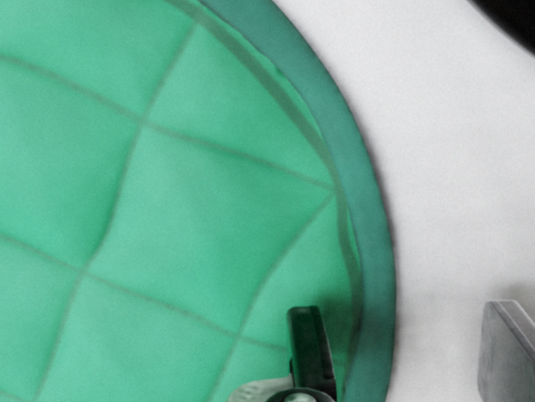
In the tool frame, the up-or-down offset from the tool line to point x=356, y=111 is 46 mm up.
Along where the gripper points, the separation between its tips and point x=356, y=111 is 17 mm.
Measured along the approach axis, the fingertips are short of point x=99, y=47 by 7 mm.
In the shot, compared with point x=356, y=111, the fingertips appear lower.
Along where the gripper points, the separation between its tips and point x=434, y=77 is 17 mm.
